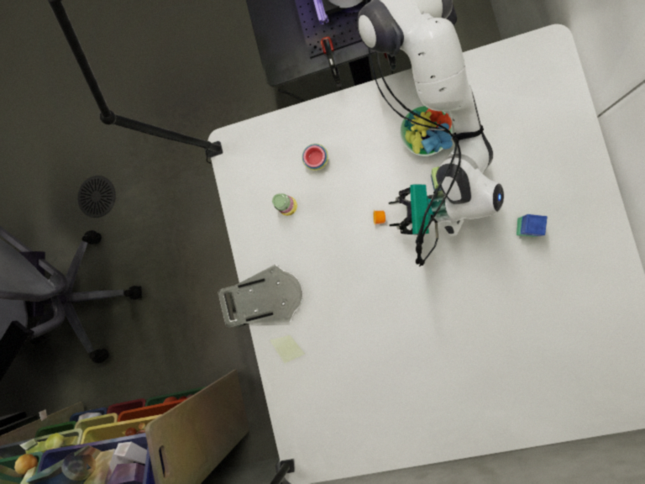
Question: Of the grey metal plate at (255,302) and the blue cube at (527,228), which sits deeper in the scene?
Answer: The grey metal plate.

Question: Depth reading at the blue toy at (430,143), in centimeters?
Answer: 132 cm.

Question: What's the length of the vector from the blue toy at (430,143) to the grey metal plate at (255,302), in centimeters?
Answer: 74 cm.

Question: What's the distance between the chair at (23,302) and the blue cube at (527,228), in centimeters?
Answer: 196 cm.

